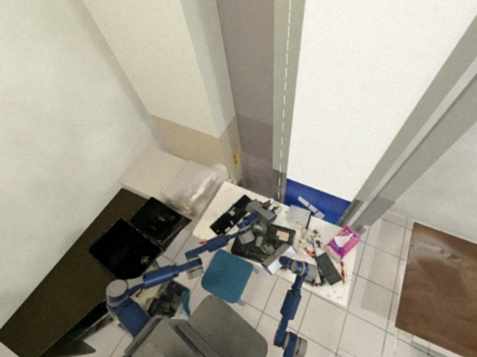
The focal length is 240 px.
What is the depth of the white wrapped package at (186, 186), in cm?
171.1
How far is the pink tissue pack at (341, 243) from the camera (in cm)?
130.6
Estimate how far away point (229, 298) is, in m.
1.530
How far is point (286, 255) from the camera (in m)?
1.079
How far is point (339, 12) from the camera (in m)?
0.568
